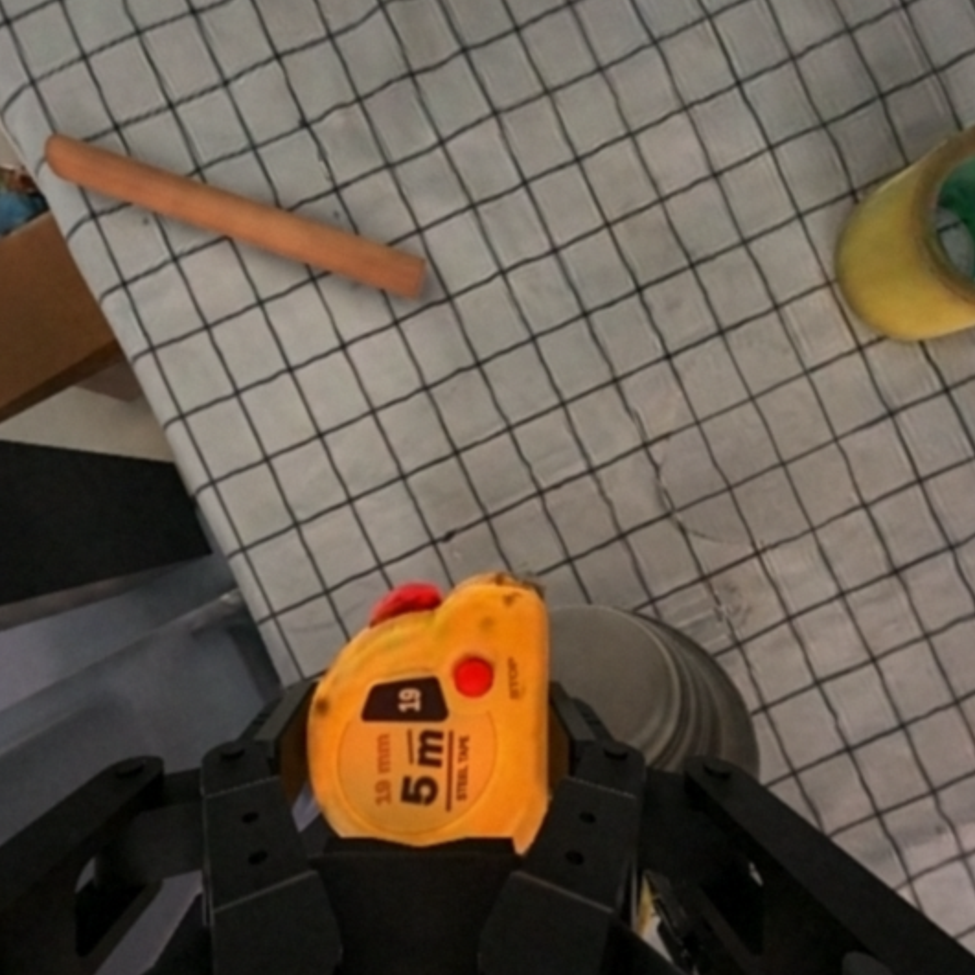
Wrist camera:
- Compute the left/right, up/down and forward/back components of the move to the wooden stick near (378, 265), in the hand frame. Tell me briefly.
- The wooden stick near (378, 265) is 33 mm left, 206 mm up and 136 mm forward.
